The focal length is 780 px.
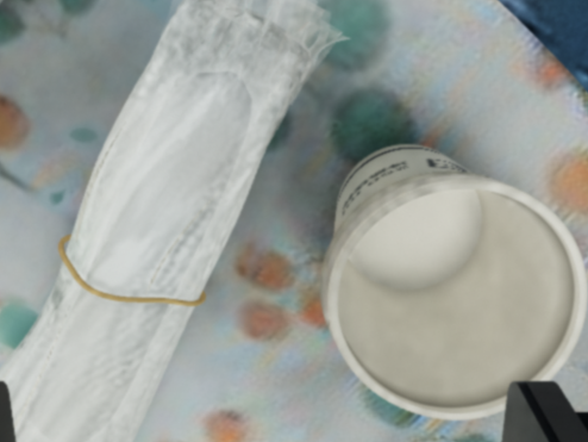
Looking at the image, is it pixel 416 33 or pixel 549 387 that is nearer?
pixel 549 387

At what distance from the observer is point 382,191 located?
22.6 centimetres

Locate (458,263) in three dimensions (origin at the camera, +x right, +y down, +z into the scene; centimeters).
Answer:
(6.4, 1.7, 30.4)

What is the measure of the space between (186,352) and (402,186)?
0.152 metres

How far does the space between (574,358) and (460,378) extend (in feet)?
0.358

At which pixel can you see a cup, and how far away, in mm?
[443,307], 290 mm

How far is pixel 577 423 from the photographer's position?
11.7cm

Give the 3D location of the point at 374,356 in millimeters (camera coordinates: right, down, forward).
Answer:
(26, 44, 251)

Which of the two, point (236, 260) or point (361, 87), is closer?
point (361, 87)

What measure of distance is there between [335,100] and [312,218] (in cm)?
4.8

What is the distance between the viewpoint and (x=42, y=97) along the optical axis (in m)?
0.298

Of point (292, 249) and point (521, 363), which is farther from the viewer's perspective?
point (292, 249)

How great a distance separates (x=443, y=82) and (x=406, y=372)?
113 mm

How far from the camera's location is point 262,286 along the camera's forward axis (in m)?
0.323

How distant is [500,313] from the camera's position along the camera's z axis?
0.266 m

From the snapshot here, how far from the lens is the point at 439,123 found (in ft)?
0.992

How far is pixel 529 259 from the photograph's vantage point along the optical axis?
254 millimetres

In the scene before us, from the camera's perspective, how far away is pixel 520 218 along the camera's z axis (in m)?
0.245
